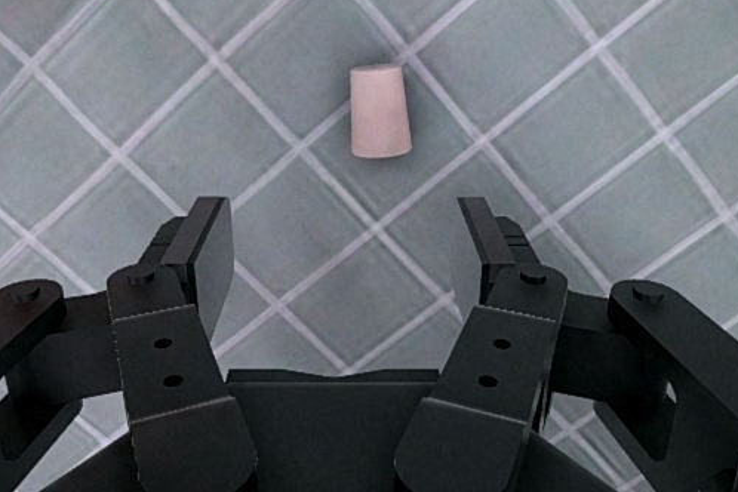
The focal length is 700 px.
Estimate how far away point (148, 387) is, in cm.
8.8
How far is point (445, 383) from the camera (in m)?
0.089
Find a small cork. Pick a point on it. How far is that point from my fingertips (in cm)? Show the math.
Where the fingertips would meet: at (341, 238), depth ≈ 16.8 cm
Small cork: at (378, 92), depth ≈ 21.4 cm
Ahead = object depth - fingertip depth = 21.4 - 16.8 = 4.6 cm
Right of the fingertips ≈ 1.0 cm
Down from the fingertips ≈ -4.2 cm
Total distance = √(ahead² + right² + down²) = √(4.6² + 1.0² + (-4.2)²) = 6.3 cm
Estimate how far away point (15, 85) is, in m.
0.231
